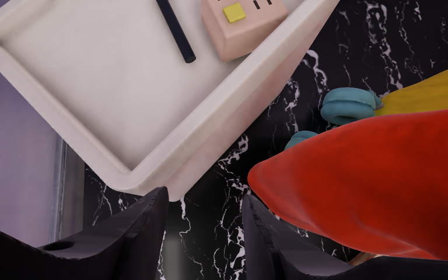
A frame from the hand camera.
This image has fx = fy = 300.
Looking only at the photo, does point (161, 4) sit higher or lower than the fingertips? Point (161, 4) is higher in the photo.
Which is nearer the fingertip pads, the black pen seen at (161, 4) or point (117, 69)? I'd say point (117, 69).
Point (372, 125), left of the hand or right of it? Right, no doubt.
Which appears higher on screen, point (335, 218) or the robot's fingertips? The robot's fingertips are higher in the 2D image.
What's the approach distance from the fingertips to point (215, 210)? I'd say 6.3 inches.
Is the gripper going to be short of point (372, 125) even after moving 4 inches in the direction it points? No.
